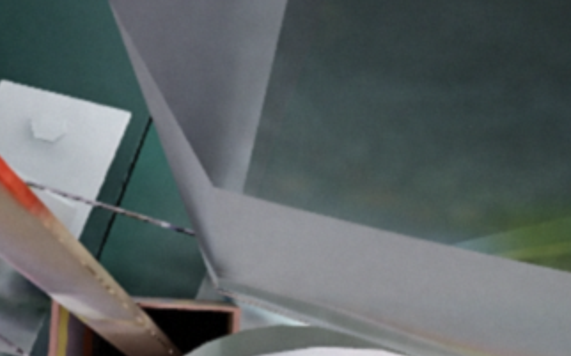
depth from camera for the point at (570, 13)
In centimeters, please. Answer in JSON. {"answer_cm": 7.3}
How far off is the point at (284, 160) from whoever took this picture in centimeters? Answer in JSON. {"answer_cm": 17.8}
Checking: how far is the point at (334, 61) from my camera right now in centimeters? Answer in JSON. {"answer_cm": 10.4}
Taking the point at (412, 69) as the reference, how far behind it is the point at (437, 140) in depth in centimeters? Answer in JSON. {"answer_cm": 2.7}
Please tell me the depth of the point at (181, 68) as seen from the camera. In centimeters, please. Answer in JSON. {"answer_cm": 3.1}
